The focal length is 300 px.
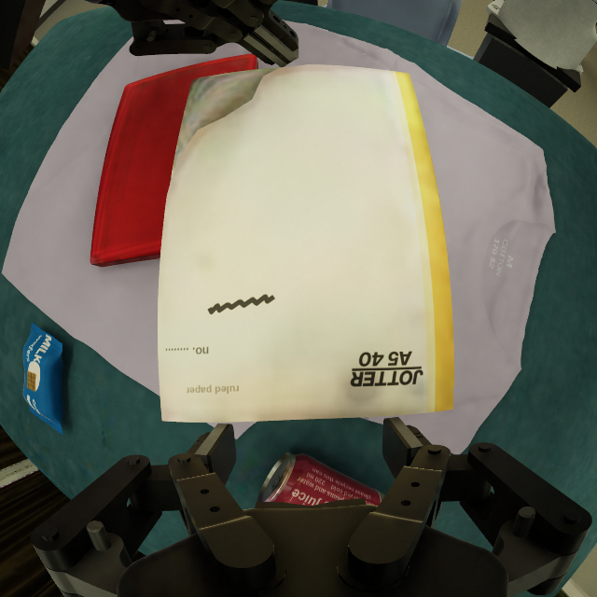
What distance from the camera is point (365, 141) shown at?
0.149 m

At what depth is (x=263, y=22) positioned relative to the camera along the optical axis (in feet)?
0.417

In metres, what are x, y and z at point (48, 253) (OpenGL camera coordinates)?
(-0.283, 0.051, -0.257)

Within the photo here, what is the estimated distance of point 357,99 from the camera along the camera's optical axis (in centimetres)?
15.4

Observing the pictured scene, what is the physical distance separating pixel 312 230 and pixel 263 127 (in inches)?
2.80

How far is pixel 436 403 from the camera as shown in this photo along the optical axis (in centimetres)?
13.0

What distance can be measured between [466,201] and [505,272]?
0.074 meters

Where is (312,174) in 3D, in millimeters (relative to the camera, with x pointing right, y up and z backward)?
(7, 64, -146)

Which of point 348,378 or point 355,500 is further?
point 348,378

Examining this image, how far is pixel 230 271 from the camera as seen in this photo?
0.141 m

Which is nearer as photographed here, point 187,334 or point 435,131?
point 187,334

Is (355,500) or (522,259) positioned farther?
(522,259)

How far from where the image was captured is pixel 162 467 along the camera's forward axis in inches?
3.64

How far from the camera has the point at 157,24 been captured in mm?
119

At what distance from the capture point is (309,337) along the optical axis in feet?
0.445

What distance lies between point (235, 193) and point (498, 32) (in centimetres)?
47.4

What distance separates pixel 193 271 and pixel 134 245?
0.432 ft
